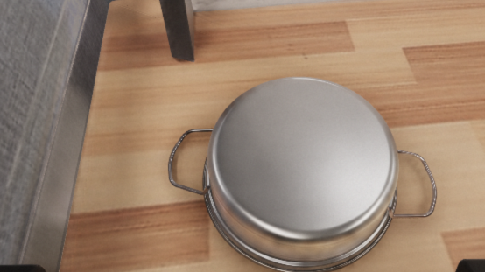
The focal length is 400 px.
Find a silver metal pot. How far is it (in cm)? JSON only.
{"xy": [262, 174], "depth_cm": 17.1}
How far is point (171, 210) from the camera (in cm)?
19.1
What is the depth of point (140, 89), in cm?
23.5
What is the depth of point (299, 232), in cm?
15.7
